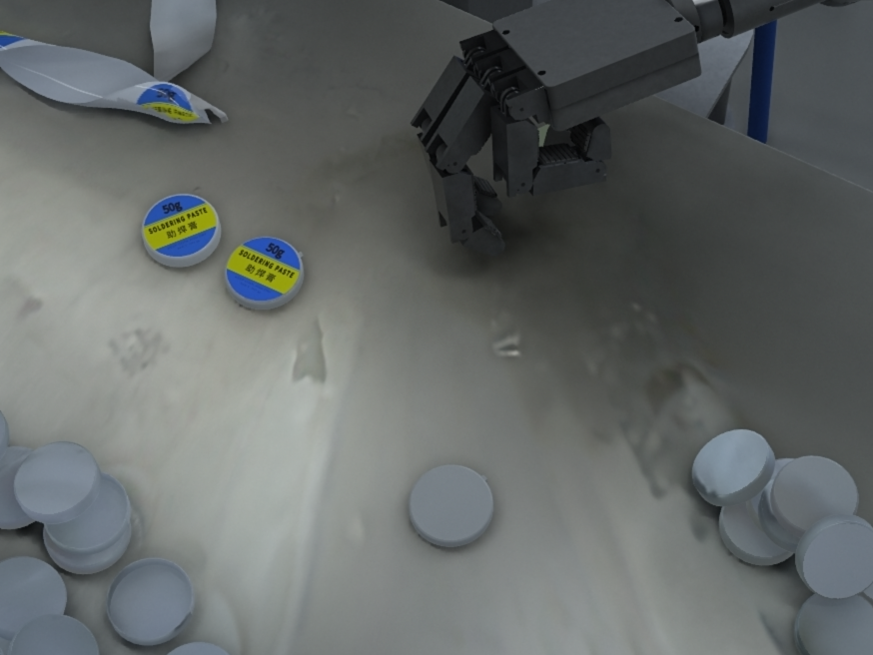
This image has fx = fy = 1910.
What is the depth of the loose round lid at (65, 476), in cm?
112.0
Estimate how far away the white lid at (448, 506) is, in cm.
116.8
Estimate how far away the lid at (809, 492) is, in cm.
116.8
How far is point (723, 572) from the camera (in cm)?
115.8
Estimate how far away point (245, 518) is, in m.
1.18
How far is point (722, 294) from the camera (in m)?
1.26
